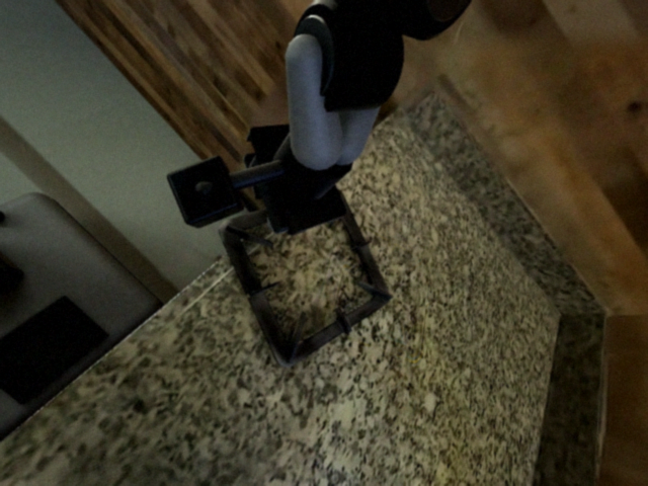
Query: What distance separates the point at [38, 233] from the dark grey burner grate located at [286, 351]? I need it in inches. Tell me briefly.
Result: Looks like 32.6 inches.
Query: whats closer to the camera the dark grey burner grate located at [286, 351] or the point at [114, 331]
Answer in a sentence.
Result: The dark grey burner grate located at [286, 351] is closer.
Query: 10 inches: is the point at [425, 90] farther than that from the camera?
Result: Yes.
